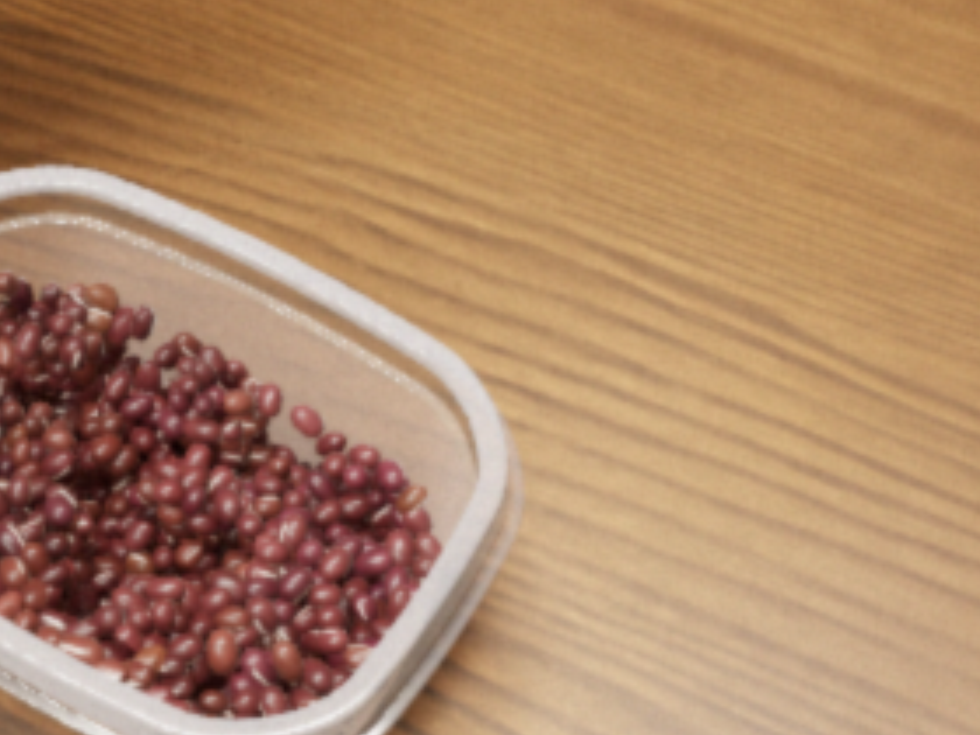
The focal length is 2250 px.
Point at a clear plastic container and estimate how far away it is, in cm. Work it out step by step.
Position in the image: (358, 397)
Edges: (10, 692), (277, 248)
Apparent span = √((277 - 10)² + (692 - 248)²) = 518 px
True span ≈ 12.0 cm
Distance = focal length × true span / apparent span = 2250 × 12.0 / 518 = 52.1 cm
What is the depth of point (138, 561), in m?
0.54
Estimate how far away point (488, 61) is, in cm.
64.9
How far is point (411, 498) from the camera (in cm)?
52.5
